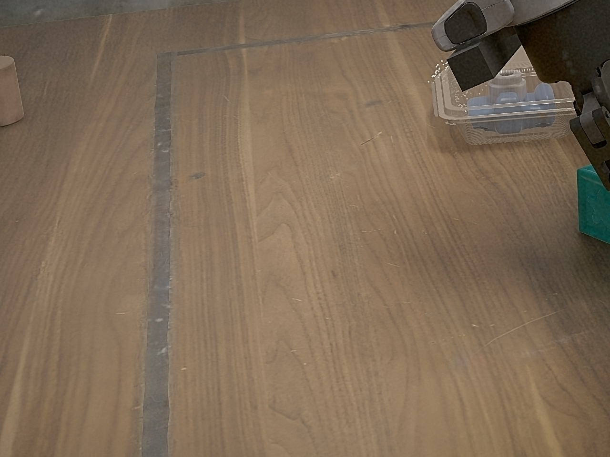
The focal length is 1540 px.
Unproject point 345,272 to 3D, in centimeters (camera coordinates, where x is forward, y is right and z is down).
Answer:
(119.9, 3.1, 3.4)

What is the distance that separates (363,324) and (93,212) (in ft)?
1.172

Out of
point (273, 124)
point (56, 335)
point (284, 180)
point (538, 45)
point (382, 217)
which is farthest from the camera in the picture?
point (273, 124)

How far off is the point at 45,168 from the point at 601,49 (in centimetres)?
64.6

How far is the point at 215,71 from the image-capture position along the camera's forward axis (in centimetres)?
173.7

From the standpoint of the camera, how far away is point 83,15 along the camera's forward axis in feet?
6.679

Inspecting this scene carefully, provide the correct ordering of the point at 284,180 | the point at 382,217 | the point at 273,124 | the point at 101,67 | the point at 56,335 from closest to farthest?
the point at 56,335 < the point at 382,217 < the point at 284,180 < the point at 273,124 < the point at 101,67

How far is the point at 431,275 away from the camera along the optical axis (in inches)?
46.35

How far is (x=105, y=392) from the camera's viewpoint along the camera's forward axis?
1057mm

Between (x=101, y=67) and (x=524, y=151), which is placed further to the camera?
(x=101, y=67)

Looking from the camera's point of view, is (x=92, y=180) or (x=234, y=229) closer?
(x=234, y=229)

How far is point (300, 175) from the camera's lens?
1404 millimetres

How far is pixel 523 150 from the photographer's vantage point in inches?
55.35

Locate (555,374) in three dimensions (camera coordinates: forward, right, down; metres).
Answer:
(1.016, 0.165, 0.096)

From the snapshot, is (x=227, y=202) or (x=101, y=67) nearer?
(x=227, y=202)

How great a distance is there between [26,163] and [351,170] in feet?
1.090

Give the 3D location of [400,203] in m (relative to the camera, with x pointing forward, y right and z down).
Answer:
(1.319, 0.081, -0.022)

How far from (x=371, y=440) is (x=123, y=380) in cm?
20.1

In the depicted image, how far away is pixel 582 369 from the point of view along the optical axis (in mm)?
1019

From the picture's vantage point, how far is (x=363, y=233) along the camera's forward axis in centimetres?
126.6

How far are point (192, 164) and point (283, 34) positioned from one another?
432 millimetres

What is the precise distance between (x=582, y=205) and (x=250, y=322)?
0.282 m

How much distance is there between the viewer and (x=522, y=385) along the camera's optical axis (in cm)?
100.8
